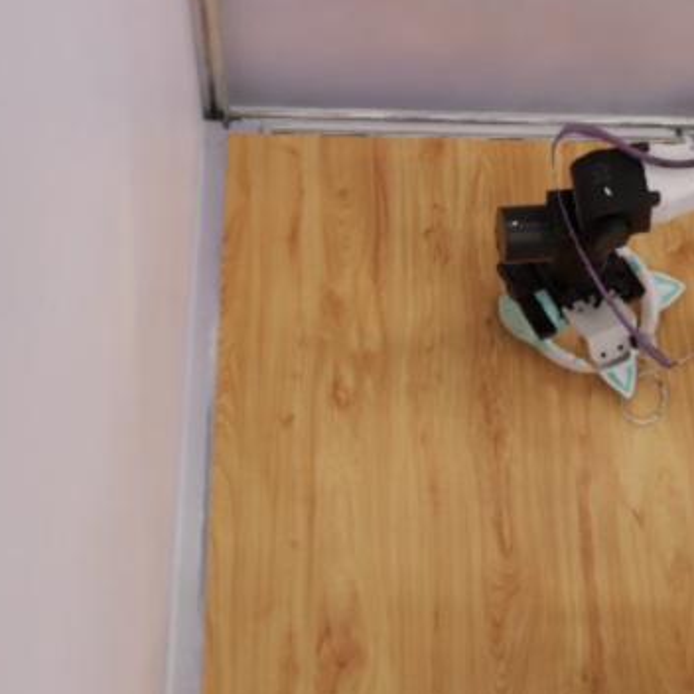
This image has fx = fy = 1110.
[INFO] depth at the spot at pixel [227, 618]: 1.3m
[INFO] est. distance the spot at pixel [450, 622] to the spot at pixel [367, 667]: 0.1m
[INFO] which farther the spot at pixel [480, 440] or the spot at pixel [620, 192]: the spot at pixel [480, 440]
[INFO] camera depth of the spot at pixel [450, 622]: 1.3m
[INFO] the spot at pixel [284, 369] camera distance: 1.4m
[INFO] depth reading for the spot at pixel [347, 667]: 1.2m
